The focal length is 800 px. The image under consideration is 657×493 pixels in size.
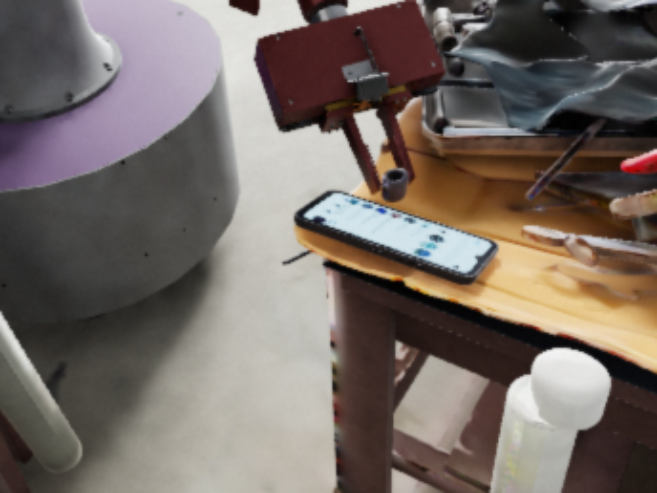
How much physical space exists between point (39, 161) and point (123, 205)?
125mm

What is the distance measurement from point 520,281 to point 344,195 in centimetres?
17.1

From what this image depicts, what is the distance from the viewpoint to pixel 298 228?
2.305 feet

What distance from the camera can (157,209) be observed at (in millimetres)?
1079

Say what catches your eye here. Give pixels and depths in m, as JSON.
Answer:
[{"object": "black smartphone", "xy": [350, 222], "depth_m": 0.701}]

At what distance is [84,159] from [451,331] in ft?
1.738

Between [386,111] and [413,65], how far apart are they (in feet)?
0.167

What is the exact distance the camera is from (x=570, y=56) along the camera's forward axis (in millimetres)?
901

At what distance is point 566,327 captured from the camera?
62.0cm

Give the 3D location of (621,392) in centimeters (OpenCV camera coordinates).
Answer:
(21.4, 10.8, 66.4)

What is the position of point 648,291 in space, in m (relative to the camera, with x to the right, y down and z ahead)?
(0.240, 0.032, 0.677)

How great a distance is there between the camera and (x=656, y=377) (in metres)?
0.654

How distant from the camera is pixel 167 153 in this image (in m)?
1.047

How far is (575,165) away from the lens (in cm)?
82.4

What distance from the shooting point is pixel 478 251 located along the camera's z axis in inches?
27.09
